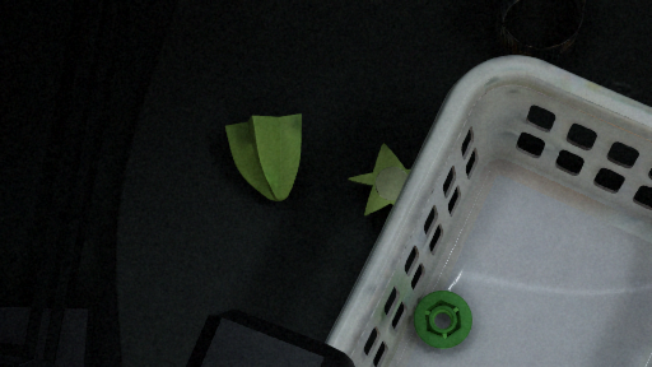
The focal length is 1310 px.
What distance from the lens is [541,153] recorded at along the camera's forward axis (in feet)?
2.55

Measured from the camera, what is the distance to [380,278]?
0.68 m

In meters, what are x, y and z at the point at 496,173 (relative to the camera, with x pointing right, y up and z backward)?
(0.105, 0.006, -0.804)

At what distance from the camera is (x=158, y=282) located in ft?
2.63

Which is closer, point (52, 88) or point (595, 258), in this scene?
point (595, 258)

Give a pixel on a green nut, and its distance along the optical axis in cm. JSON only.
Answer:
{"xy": [424, 330], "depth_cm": 76.8}

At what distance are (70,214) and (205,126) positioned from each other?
0.332 feet

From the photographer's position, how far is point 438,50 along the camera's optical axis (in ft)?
2.73

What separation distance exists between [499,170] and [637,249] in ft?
0.31

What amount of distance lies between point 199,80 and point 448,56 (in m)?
0.16

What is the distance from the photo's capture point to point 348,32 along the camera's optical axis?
0.84 m

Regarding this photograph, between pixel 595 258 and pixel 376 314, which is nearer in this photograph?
pixel 376 314

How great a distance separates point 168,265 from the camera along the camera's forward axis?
0.80m

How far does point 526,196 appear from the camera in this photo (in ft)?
2.62

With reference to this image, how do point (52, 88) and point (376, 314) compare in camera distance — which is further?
point (52, 88)

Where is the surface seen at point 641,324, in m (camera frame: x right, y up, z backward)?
(0.187, -0.084, -0.775)

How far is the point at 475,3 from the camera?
84.0cm

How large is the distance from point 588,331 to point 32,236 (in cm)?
34.6
